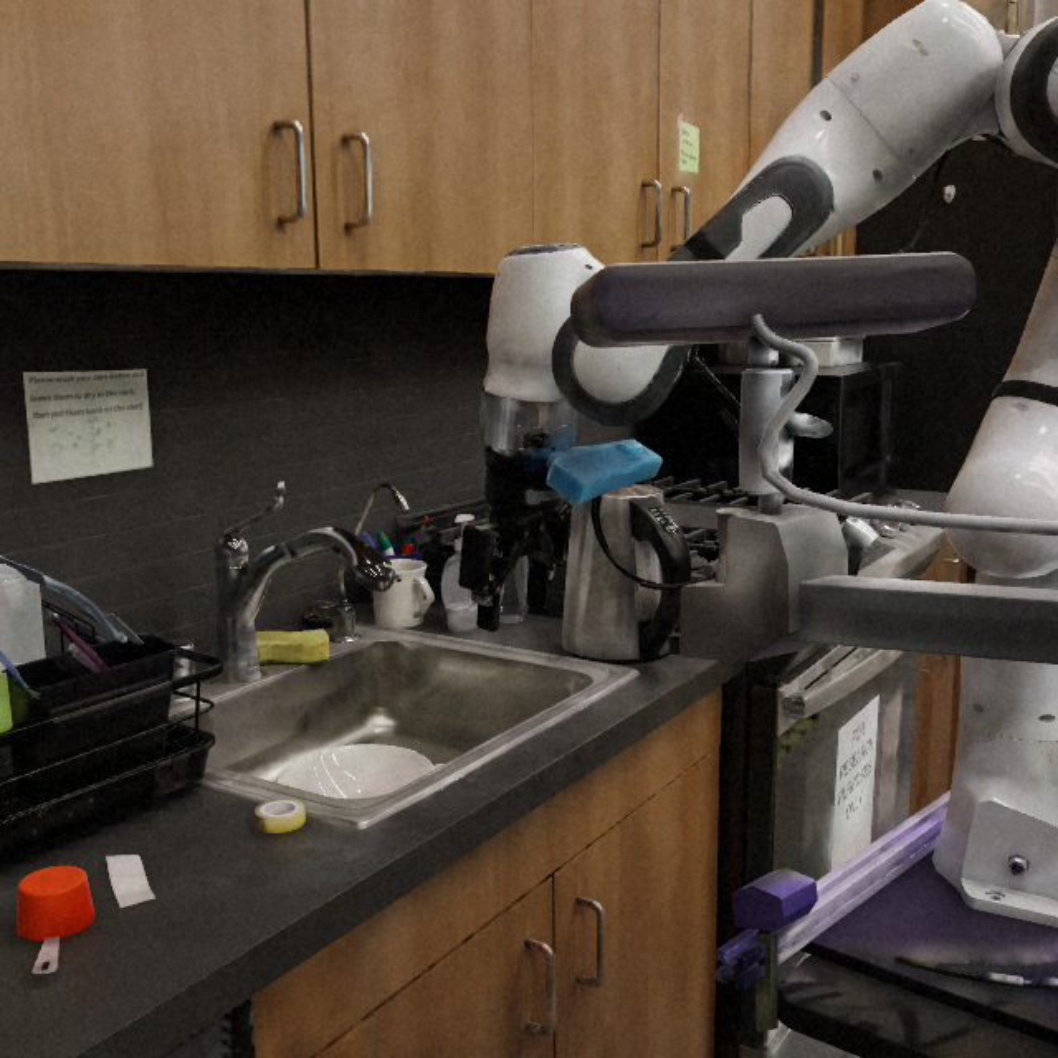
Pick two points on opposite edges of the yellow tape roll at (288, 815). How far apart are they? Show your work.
Real span ≈ 4.6 cm
Edge pixels: (254, 815), (305, 815)
Span in the image = 305 - 254 = 51 px
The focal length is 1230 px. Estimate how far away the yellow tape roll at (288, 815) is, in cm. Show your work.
Depth = focal length · real span / span in the image = 1230 · 4.6 / 51 = 110.9 cm
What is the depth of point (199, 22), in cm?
119.0
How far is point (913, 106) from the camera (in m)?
0.92
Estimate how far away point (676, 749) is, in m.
1.59
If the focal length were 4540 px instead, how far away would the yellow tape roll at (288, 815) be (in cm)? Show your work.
Depth = focal length · real span / span in the image = 4540 · 4.6 / 51 = 409.5 cm
